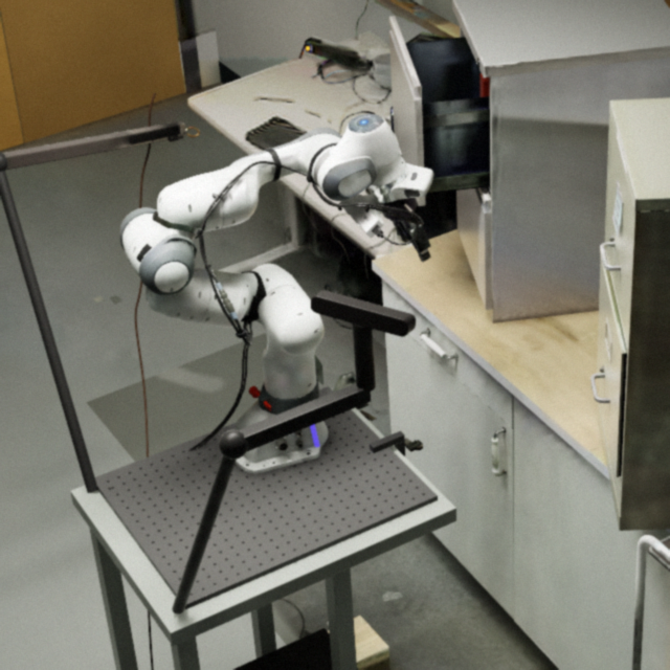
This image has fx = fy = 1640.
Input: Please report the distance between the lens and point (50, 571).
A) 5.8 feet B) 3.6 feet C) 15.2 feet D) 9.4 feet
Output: C
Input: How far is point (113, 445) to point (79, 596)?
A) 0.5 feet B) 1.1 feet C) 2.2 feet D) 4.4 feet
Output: C
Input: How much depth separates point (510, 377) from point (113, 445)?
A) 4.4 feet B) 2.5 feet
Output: A
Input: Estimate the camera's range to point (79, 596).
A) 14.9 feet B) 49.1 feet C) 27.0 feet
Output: A
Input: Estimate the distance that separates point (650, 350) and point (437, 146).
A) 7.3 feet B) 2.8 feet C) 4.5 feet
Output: B
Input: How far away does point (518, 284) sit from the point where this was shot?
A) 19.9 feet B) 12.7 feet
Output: B
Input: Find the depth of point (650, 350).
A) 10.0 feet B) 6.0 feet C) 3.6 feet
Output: A
